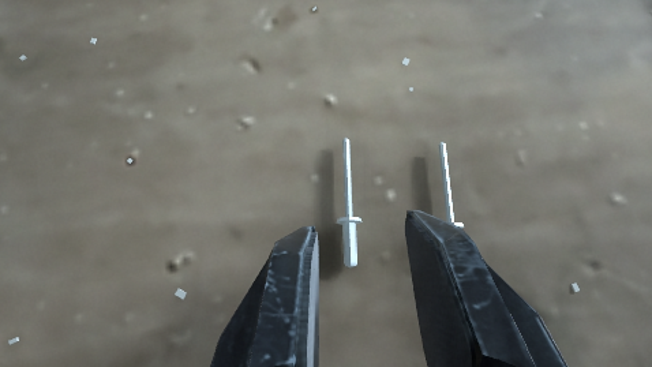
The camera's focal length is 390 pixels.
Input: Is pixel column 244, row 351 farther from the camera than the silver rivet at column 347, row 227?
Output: no
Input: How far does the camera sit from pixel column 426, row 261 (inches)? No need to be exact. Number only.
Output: 3
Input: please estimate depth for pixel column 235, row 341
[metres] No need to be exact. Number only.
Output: 0.06
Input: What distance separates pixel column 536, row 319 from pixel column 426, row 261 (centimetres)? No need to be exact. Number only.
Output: 2
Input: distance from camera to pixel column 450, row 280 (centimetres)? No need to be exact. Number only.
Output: 7
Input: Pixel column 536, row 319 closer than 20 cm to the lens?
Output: yes
